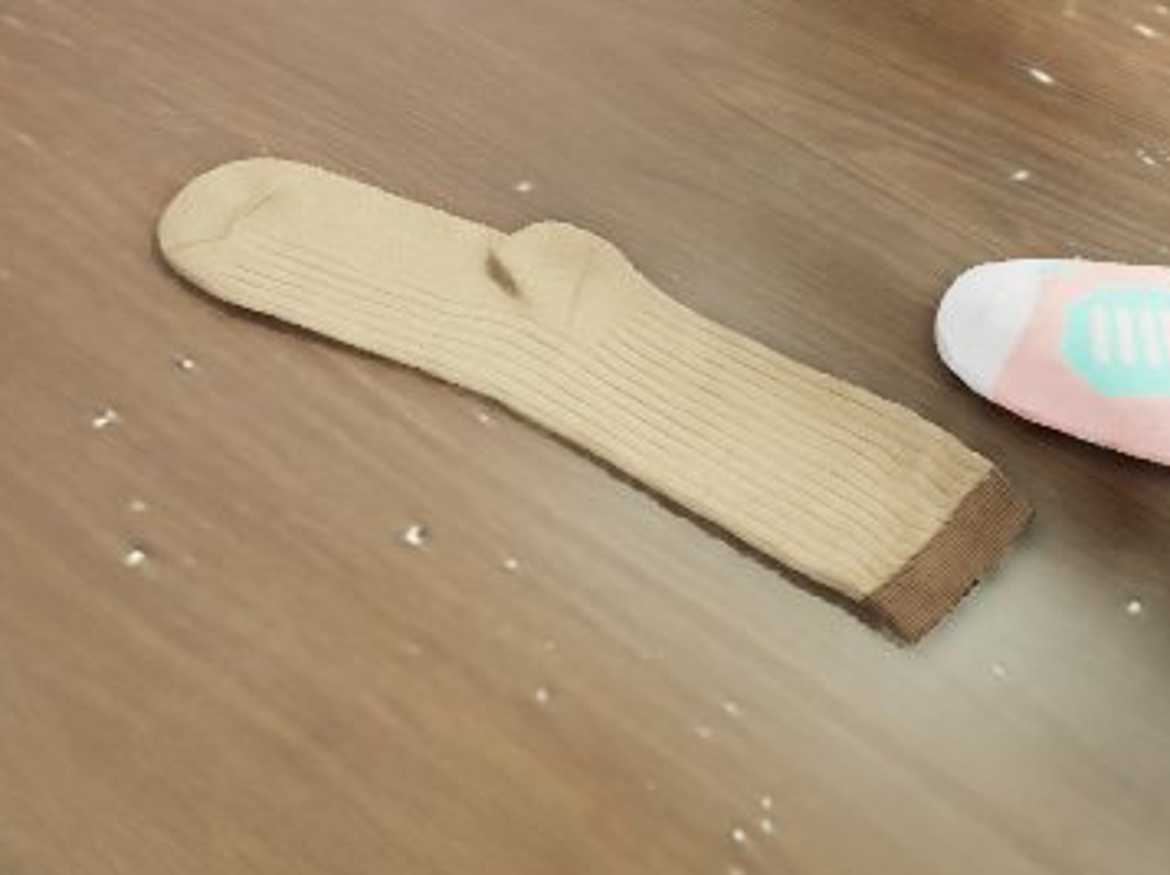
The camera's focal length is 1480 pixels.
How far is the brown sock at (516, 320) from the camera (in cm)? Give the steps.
Physical size ~ 31.1 cm
Edge pixels: (216, 170), (992, 560)
Size in pixels = sqrt((992 - 216)**2 + (560 - 170)**2) = 868 px
Depth = focal length * physical size / size in pixels = 1480 * 31.1 / 868 = 53.0 cm
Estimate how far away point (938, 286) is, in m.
0.54
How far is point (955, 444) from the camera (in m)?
0.49
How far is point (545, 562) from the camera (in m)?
0.46
